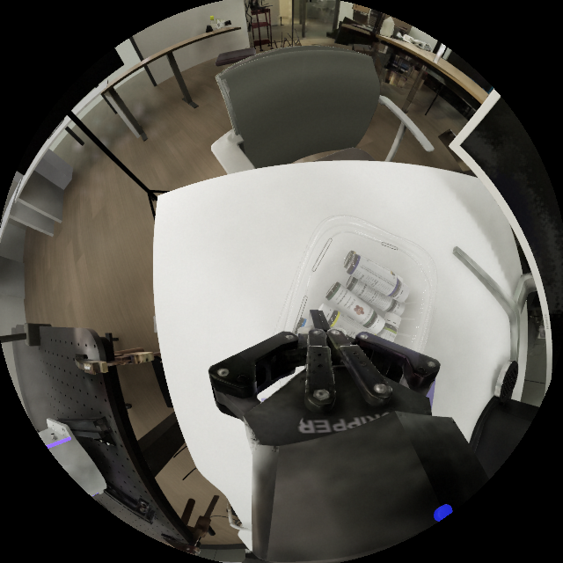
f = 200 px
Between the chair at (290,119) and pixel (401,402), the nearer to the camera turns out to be pixel (401,402).
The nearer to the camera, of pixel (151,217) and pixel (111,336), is pixel (111,336).
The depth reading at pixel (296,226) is 25 centimeters.
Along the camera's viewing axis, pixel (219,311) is 24 centimeters out.
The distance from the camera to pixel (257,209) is 26 centimeters.
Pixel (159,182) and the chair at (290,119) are 119 centimeters apart.
